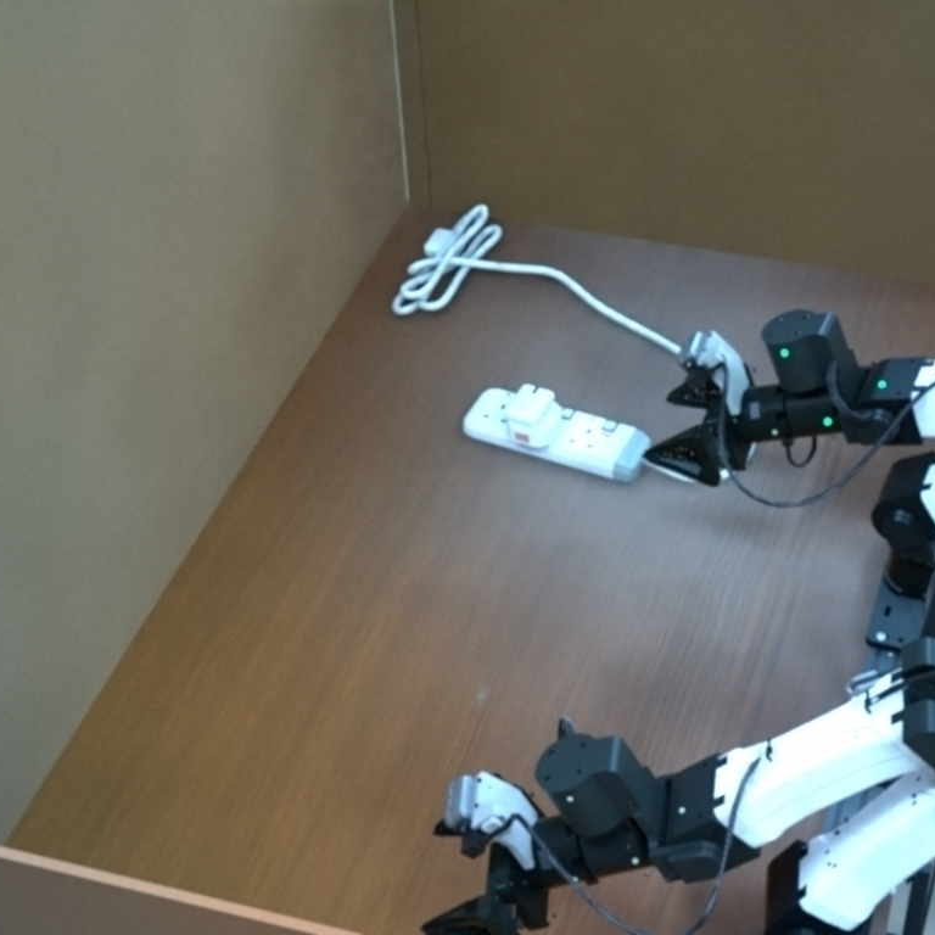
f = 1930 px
(1) Wider than 0.04 meters? I mean the charger located at (530,412).
a. Yes
b. No
Solution: a
(2) Tell me how far into the scene the white power cord located at (444,244) sits, measured from the camera.
a. 5.11 meters
b. 2.48 meters
c. 10.54 meters
Solution: b
(3) How far does the camera sit from the white power strip located at (614,449)?
a. 4.51 meters
b. 2.17 meters
Solution: b
